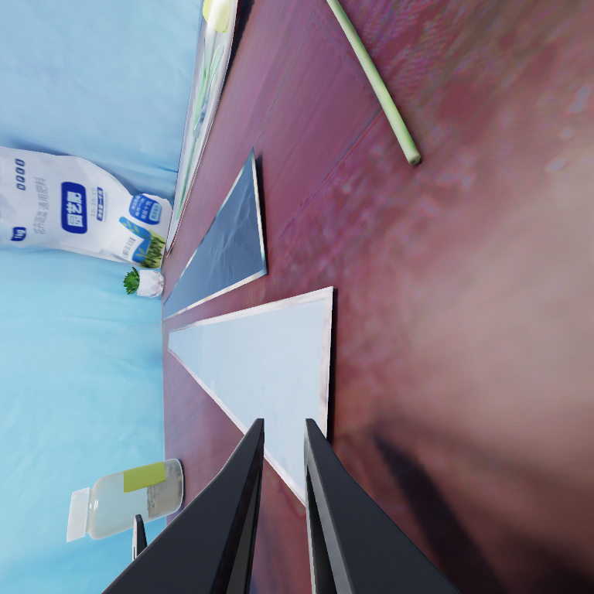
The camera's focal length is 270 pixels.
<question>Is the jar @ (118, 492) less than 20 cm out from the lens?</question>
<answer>No</answer>
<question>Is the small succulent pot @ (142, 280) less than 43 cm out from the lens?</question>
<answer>No</answer>
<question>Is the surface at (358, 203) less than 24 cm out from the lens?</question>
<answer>Yes</answer>
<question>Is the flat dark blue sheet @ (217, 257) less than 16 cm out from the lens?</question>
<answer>No</answer>
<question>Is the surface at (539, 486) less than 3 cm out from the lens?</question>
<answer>No</answer>
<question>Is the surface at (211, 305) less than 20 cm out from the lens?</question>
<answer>No</answer>
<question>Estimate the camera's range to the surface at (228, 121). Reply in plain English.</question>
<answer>The camera sees the surface at (228, 121) at a depth of 31.7 cm.</answer>
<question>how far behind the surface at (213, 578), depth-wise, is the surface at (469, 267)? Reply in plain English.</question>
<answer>The depth gap between the surface at (213, 578) and the farther surface at (469, 267) is 5.2 cm.</answer>
